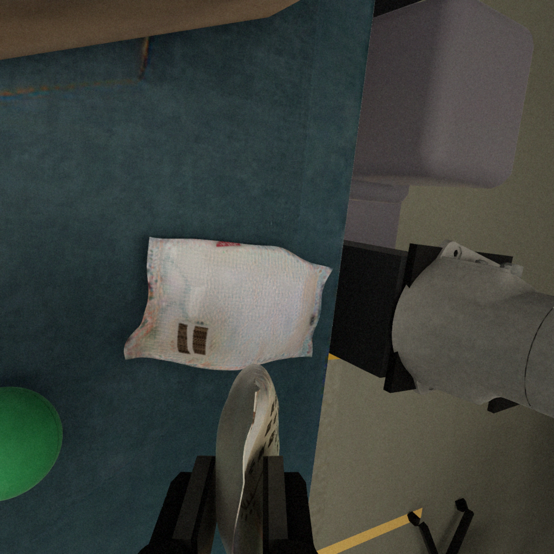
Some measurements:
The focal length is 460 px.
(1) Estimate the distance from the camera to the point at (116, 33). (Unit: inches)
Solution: 10.2 inches
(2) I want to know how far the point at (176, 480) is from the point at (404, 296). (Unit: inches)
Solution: 15.7 inches
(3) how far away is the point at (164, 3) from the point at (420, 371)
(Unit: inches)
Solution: 17.4 inches
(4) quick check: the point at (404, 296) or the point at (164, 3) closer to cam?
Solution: the point at (164, 3)
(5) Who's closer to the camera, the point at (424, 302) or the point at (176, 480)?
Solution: the point at (176, 480)
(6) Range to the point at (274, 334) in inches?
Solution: 15.0 inches
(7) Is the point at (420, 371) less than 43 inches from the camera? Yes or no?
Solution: yes
